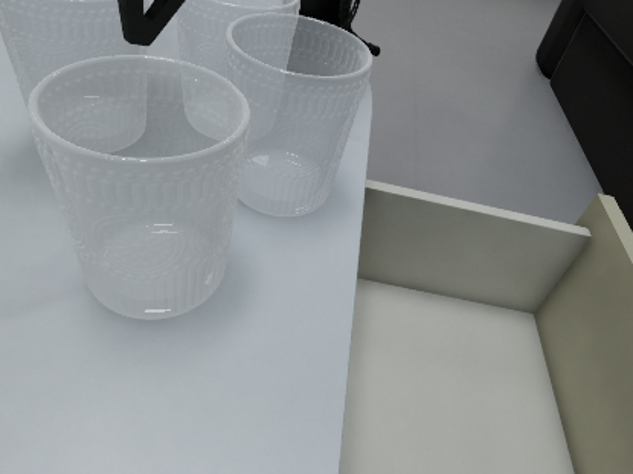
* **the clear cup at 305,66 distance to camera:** 11.8 inches.
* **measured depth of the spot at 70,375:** 8.4 inches.
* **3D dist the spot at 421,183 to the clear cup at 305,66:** 29.4 inches.
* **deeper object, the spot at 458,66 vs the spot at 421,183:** The spot at 458,66.
